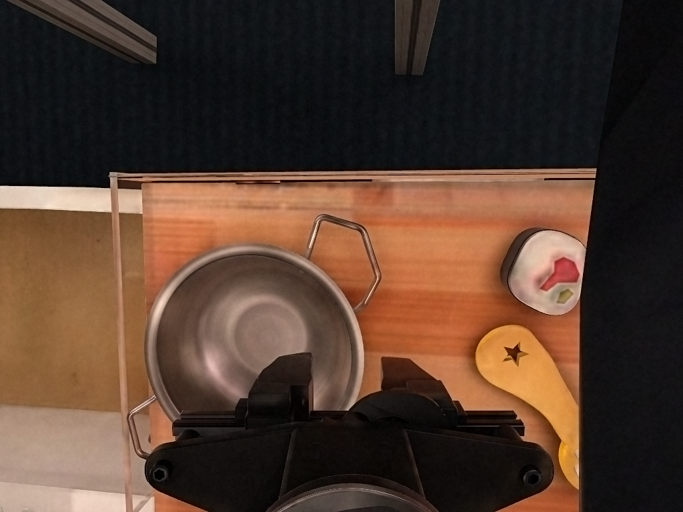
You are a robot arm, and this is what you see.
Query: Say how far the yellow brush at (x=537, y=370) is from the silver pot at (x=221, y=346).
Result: approx. 14.4 cm
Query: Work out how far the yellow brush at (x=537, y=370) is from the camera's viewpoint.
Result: approx. 22.9 cm
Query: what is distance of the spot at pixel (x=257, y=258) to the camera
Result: approx. 23.2 cm
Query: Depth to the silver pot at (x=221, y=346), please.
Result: approx. 25.2 cm
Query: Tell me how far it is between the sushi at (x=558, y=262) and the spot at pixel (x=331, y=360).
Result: approx. 10.7 cm
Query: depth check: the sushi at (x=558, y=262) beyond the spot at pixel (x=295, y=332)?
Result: no
